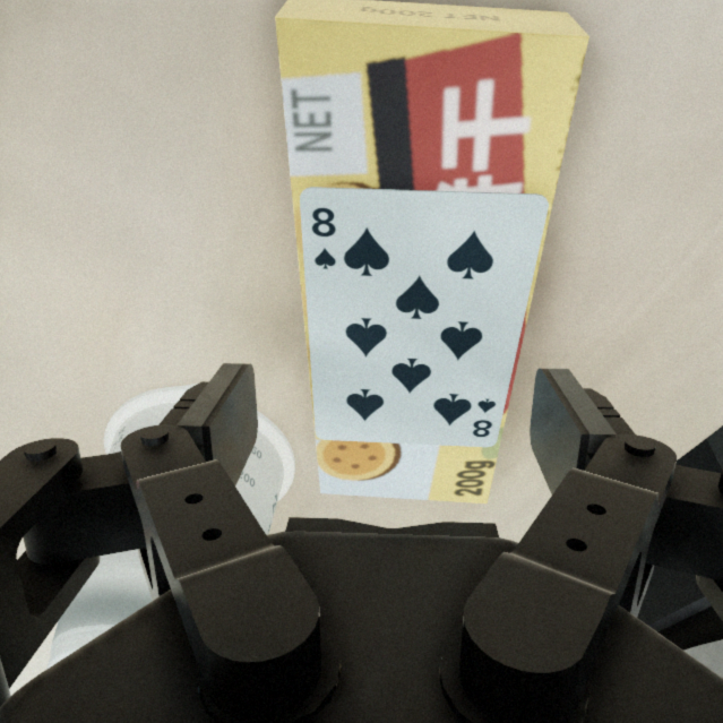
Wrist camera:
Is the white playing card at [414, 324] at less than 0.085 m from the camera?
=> no
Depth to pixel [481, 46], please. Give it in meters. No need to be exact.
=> 0.12 m
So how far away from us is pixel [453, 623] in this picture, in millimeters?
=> 70 mm
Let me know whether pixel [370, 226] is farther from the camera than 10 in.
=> no
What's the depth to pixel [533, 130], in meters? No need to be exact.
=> 0.13 m
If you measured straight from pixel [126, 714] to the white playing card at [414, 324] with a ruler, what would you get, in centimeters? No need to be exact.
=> 12 cm
